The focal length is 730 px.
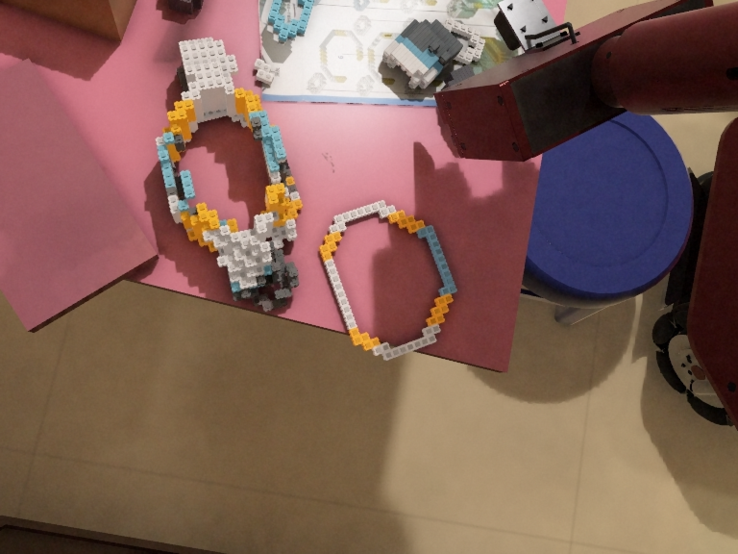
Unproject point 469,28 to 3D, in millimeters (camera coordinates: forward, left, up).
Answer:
(569, -79, 194)

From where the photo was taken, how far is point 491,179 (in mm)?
563

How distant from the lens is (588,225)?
91.4 centimetres

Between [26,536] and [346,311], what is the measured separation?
656 millimetres

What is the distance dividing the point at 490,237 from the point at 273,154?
17.9cm

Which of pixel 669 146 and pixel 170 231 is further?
pixel 669 146

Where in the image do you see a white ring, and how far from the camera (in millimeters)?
(475, 40), 569 millimeters

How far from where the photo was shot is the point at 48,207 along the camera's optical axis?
48.2cm

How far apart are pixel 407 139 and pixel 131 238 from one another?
0.216 metres

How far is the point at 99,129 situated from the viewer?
1.680 ft

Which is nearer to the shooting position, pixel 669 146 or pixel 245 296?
pixel 245 296

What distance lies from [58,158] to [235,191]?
12.0cm

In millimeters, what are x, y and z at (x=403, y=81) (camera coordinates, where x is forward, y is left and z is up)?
(560, -26, 151)

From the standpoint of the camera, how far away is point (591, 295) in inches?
35.46

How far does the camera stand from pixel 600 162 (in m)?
0.931

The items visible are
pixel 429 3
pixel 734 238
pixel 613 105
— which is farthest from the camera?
pixel 734 238

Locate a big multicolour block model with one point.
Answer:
(203, 84)

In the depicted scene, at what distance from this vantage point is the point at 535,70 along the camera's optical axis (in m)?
0.372

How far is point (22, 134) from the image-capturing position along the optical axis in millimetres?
486
